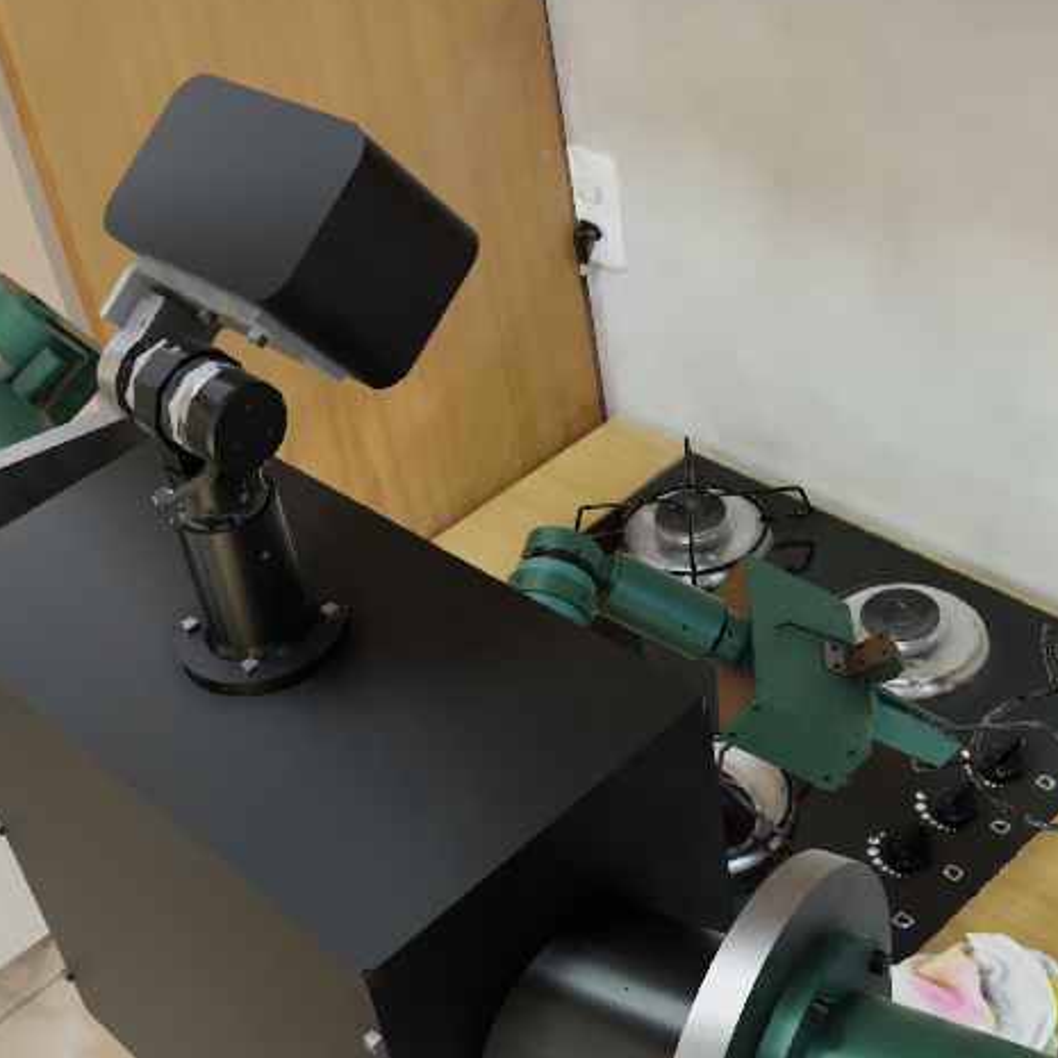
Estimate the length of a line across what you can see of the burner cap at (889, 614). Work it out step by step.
Physical span ≈ 6.4 cm
Edges: (860, 614), (939, 614)
Span in pixels = 939 - 860 = 79 px
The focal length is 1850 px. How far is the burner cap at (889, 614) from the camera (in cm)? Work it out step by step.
Distance = focal length × physical span / span in pixels = 1850 × 6.4 / 79 = 149.9 cm
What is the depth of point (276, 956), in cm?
63.9
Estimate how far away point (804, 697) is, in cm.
117.7
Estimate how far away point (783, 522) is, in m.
1.700
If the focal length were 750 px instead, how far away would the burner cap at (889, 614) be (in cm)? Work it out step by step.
Distance = focal length × physical span / span in pixels = 750 × 6.4 / 79 = 60.8 cm
